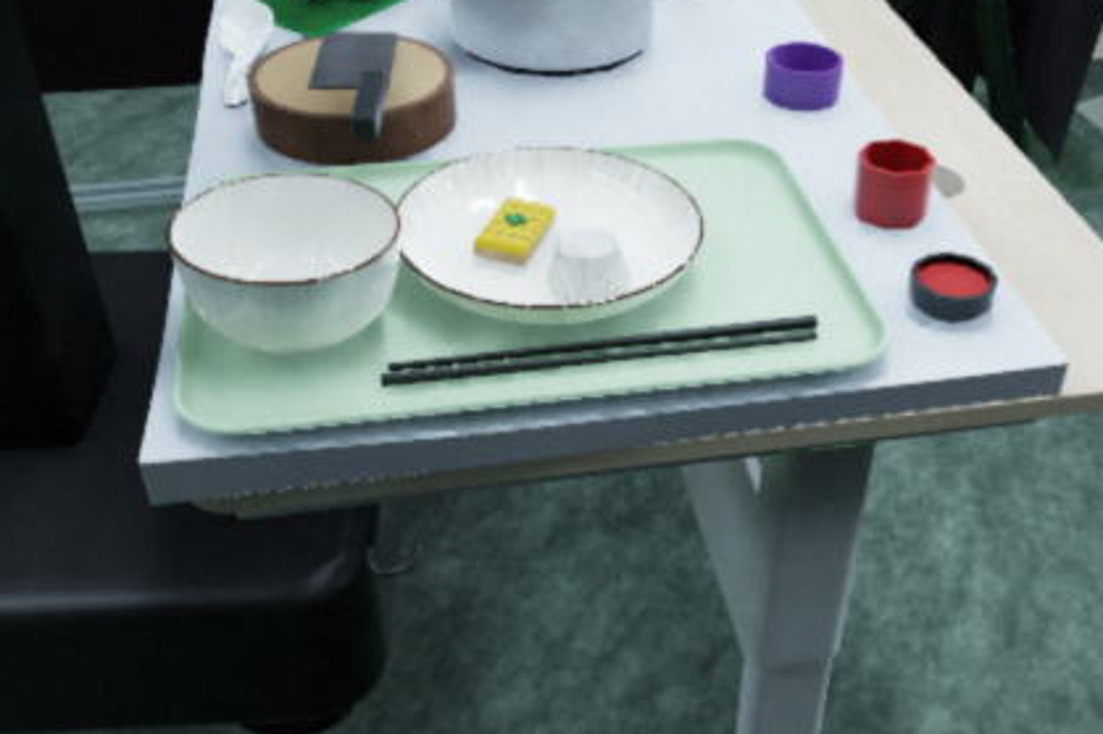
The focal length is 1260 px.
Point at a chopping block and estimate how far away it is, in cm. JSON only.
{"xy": [422, 69], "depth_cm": 88.7}
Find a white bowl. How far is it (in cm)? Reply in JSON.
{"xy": [333, 256], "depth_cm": 71.2}
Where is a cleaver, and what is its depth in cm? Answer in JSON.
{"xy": [340, 64], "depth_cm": 88.3}
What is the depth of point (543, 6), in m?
0.93
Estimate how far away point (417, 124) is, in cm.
85.2
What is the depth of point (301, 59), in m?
0.89
